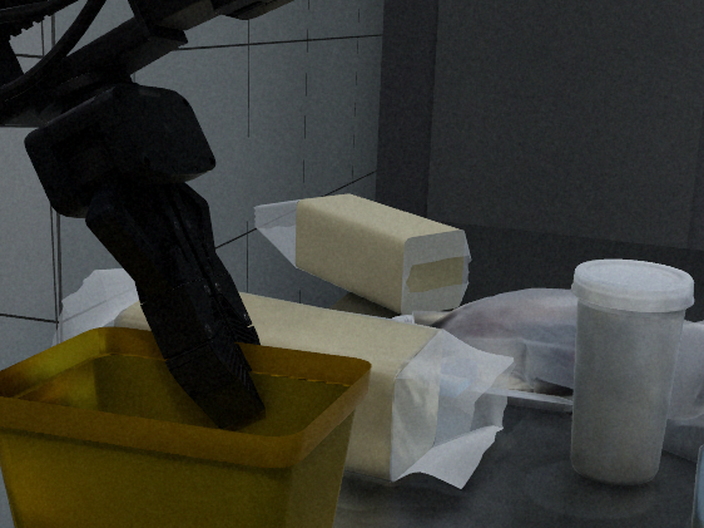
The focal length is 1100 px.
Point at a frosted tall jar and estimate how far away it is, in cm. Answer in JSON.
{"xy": [638, 379], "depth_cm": 72.9}
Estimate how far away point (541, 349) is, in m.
0.93
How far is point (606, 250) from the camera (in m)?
1.48
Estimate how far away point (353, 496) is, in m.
0.71
